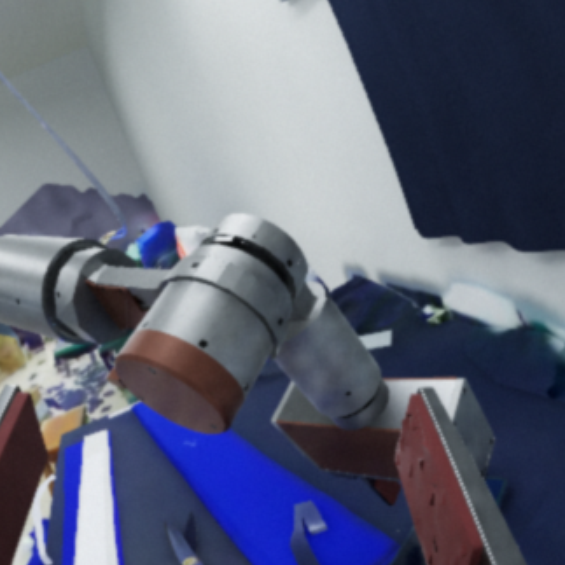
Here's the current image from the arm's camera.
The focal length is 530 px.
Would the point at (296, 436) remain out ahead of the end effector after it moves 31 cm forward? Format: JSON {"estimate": false}
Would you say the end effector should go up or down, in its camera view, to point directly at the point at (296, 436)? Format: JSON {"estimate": "down"}
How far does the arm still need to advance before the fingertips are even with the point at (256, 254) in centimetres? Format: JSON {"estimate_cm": 16.9}
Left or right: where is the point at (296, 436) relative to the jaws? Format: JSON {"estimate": "right"}
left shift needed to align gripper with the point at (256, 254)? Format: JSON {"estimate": false}
